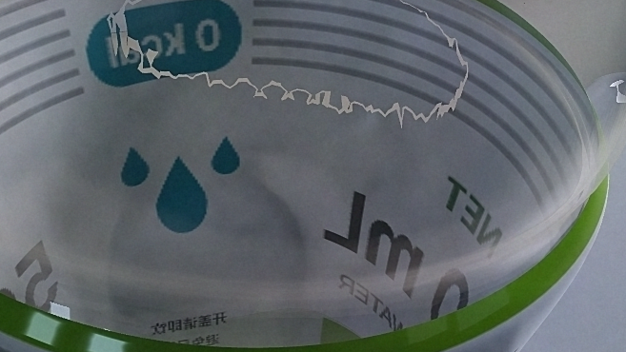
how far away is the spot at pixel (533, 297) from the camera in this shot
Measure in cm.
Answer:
Approximately 5.0 centimeters.
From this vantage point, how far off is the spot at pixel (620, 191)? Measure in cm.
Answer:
Roughly 31.3 centimeters from the viewpoint.
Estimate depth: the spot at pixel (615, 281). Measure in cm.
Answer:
Looks like 26.9 centimeters.
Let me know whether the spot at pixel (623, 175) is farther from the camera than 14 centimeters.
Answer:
yes
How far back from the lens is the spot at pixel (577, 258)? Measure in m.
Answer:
Close to 0.054 meters.
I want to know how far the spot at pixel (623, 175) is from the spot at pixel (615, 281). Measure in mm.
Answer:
71 millimeters
